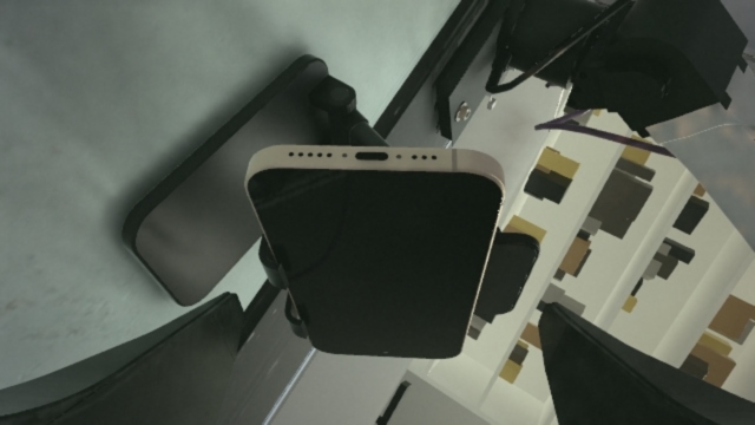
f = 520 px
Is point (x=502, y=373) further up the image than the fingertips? No.
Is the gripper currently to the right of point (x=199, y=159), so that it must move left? Yes.
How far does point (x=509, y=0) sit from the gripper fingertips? Around 30.4 centimetres to point (x=509, y=0).
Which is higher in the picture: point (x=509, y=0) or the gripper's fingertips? Point (x=509, y=0) is higher in the picture.
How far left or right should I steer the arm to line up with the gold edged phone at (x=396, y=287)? It comes to 0.3 centimetres to the right.
